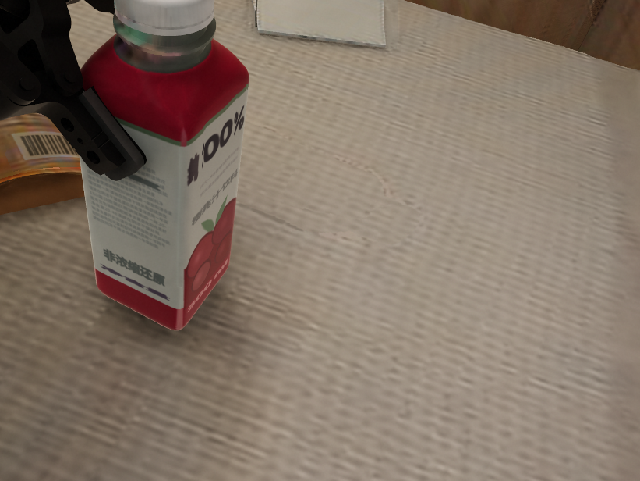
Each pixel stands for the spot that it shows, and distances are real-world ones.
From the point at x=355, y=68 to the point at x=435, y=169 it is 14 cm.
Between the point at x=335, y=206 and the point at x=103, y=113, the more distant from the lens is the point at x=335, y=206.
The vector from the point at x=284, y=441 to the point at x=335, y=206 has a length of 18 cm.
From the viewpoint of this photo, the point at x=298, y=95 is 55 cm away.
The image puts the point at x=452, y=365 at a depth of 39 cm.
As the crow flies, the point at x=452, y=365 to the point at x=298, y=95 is 27 cm.
